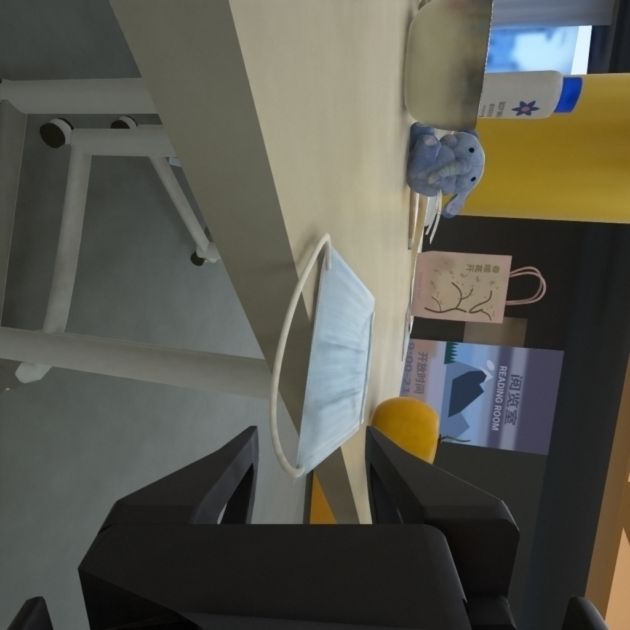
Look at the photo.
Tell me by how much the blue plush toy at (442, 173) is farther from the camera than the bowl at (456, 59). Tell me briefly. -> 14.0 centimeters behind.
Tell me by how much the pink paper gift bag at (439, 283) is farther from the camera than the white bottle at (541, 88). Tell me briefly. -> 39.4 centimeters behind.
Tell me by how much pixel (400, 255) is farther from the camera than pixel (382, 195). Tell me briefly. -> 25.2 centimeters behind.
Tell me by how much the blue face mask at (346, 378) is farther from the camera than pixel (352, 595). Tell me briefly. -> 16.6 centimeters behind.
Tell me by how much pixel (368, 418) is farther from the camera than pixel (115, 622). Tell me briefly. -> 32.1 centimeters behind.
I'm wondering how far the bowl at (456, 59) is from the blue plush toy at (442, 173). Tell me briefly. -> Close to 15.0 centimeters.
Is pixel (434, 303) less than 200 centimeters away from where the picture was taken? Write 1 for yes and 0 for no. -> 1
Under 40 centimeters from the camera, pixel (314, 458)? Write 1 for yes and 0 for no. -> 1
